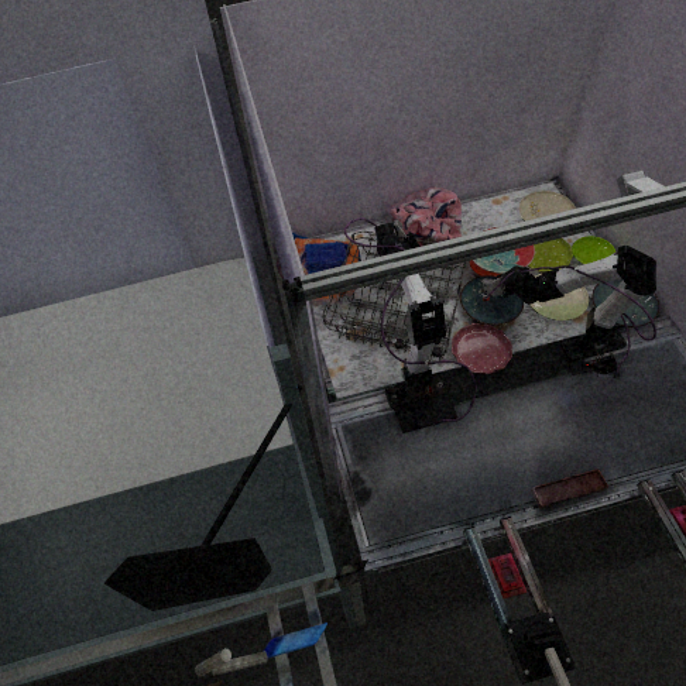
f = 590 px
depth at the reddish brown tray @ (546, 490) - 1.74 meters
point (570, 239) camera range - 2.26 meters
distance camera to point (364, 441) - 1.86 meters
the pink plate @ (483, 352) distance from lens - 2.00 meters
